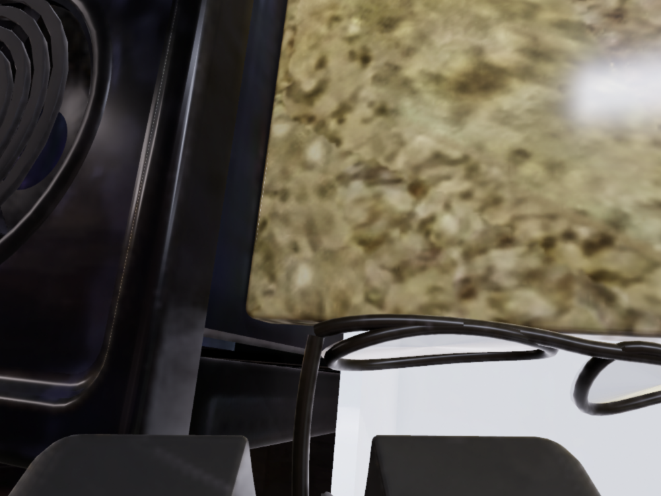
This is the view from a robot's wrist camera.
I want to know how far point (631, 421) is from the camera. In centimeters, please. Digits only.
26.8
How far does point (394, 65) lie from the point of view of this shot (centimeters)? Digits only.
23.2
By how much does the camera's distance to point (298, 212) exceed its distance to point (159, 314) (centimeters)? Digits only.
6.2
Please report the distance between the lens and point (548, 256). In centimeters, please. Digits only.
18.3
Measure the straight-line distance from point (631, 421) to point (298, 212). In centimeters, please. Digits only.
21.8
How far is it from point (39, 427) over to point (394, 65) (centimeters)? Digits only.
21.1
